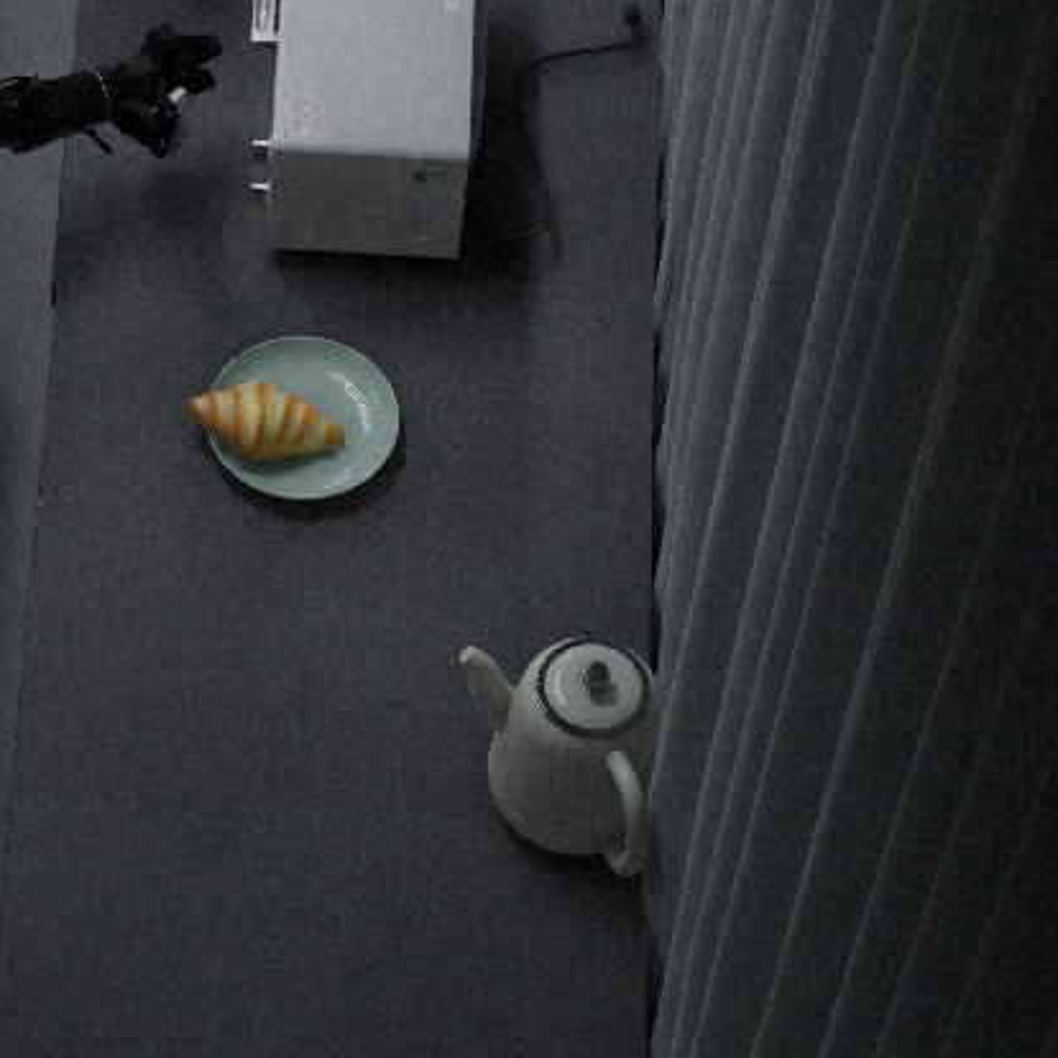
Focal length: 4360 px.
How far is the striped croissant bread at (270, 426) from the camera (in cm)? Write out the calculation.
Real size ≈ 13.2 cm
Edge pixels: (204, 393), (321, 452)
Size in pixels = sqrt((321 - 204)^2 + (452 - 393)^2) = 131 px
Distance = focal length * real size / size in pixels = 4360 * 13.2 / 131 = 439.3 cm
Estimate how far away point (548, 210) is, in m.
4.549
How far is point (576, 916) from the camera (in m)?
4.116
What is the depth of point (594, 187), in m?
4.583
